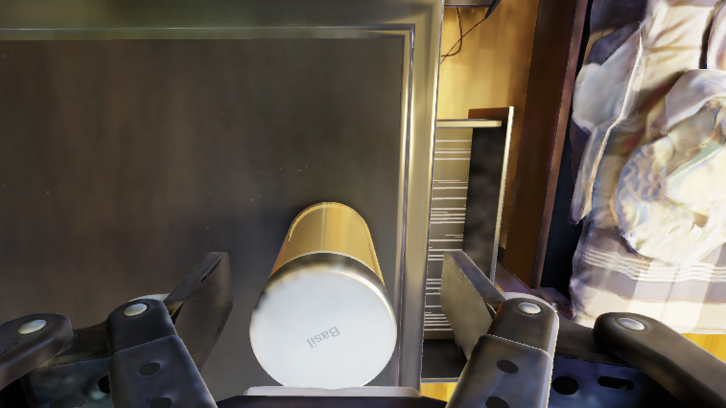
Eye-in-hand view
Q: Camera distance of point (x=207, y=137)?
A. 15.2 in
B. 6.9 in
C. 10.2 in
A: B.
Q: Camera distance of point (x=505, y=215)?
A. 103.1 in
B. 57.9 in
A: B.
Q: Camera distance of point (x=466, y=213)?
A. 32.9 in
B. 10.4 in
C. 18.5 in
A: A.
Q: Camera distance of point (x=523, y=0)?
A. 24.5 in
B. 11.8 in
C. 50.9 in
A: C.
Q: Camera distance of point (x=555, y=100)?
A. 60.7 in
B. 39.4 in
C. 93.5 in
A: B.
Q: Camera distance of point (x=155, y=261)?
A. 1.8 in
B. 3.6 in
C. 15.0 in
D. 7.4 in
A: D.
